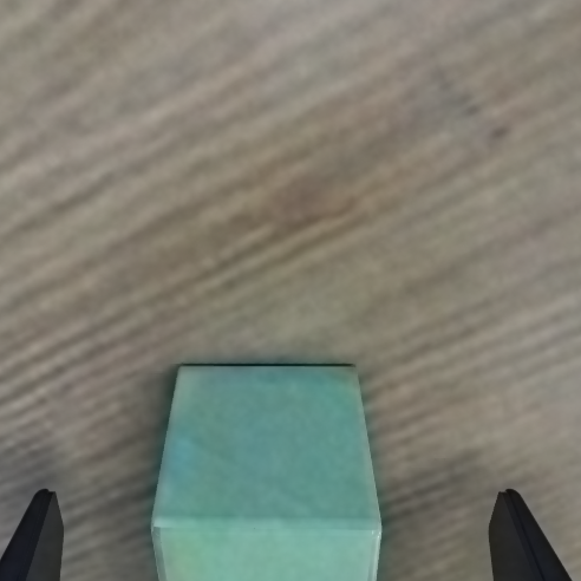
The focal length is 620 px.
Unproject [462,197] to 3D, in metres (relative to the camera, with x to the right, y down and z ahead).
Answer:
(0.024, -0.014, 0.088)

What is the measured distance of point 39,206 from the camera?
0.087 meters

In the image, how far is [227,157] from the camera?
3.28 inches

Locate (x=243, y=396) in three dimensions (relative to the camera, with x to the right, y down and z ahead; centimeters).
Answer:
(-0.8, 1.6, 10.1)

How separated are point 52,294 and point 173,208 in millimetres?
26

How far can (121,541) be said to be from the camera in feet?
0.448

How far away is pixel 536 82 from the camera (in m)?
0.078

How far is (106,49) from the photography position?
0.073 meters

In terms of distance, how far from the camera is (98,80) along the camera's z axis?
0.249 feet

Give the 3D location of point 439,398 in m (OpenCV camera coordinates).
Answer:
(0.025, 0.017, 0.113)

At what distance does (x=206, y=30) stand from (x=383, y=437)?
0.078 metres

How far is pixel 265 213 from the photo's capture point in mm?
89

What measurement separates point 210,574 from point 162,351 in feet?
0.107

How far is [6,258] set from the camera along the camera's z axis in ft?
0.305

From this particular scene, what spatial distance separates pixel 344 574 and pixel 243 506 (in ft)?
0.054

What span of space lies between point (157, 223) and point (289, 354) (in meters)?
0.032

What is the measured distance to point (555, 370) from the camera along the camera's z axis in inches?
4.30
